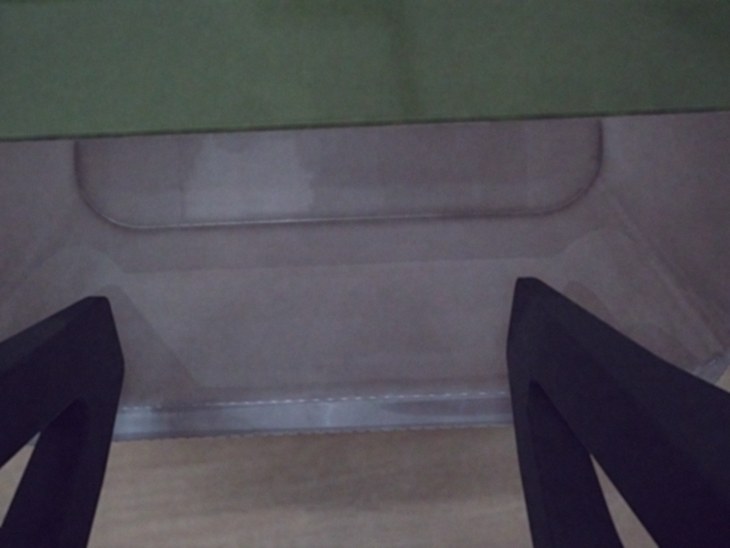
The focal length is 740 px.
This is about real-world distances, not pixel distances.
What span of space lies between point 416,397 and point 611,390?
59mm

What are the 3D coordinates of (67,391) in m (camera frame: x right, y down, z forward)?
(-0.036, 0.014, 0.090)

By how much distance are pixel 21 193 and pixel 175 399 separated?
0.192 ft

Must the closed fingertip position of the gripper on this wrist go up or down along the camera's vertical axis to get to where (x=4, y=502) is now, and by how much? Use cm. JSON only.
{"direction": "down", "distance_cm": 5.1}

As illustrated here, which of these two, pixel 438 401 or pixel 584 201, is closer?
pixel 438 401

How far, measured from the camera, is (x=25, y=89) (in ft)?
0.198

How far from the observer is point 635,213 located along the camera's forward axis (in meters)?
0.154

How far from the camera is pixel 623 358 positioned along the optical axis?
0.234ft

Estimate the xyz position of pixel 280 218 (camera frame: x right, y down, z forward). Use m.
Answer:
(-0.020, -0.013, 0.175)

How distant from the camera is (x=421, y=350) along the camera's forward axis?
0.436 feet

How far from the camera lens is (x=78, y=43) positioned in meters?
0.060

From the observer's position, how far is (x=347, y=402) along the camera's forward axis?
123 millimetres

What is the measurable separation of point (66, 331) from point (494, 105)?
0.059 meters

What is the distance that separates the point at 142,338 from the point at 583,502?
0.086 metres

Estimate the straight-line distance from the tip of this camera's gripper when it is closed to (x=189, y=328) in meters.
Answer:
0.042

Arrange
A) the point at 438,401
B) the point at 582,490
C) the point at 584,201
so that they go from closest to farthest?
the point at 582,490 → the point at 438,401 → the point at 584,201

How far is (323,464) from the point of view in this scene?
189 mm

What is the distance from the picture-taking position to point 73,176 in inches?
6.85

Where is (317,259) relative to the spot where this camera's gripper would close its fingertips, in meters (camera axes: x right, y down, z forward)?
(-0.003, -0.010, 0.053)

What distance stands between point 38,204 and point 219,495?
8.5cm

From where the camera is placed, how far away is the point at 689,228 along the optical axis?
0.436ft

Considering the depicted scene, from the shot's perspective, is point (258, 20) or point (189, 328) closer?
point (258, 20)

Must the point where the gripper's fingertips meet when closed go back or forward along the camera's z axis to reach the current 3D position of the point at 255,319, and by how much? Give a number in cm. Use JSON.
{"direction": "forward", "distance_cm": 3.5}

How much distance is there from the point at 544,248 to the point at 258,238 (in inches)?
2.53

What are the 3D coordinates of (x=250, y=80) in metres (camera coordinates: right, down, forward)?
(-0.009, -0.016, 0.060)

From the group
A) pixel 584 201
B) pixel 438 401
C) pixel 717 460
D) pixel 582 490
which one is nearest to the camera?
pixel 717 460

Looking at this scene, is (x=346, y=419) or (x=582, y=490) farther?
(x=346, y=419)
